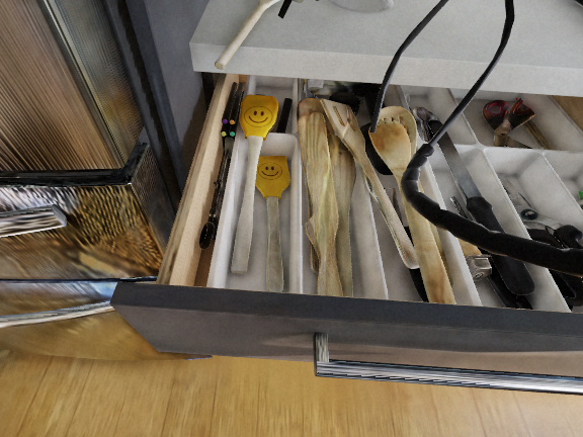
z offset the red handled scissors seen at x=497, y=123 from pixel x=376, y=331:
343 mm
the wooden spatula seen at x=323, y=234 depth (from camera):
392 mm
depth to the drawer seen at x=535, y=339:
265 mm
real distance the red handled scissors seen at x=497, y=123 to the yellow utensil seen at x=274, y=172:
443 mm
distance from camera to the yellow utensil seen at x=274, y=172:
479 mm
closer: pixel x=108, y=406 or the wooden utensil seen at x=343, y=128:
the wooden utensil seen at x=343, y=128
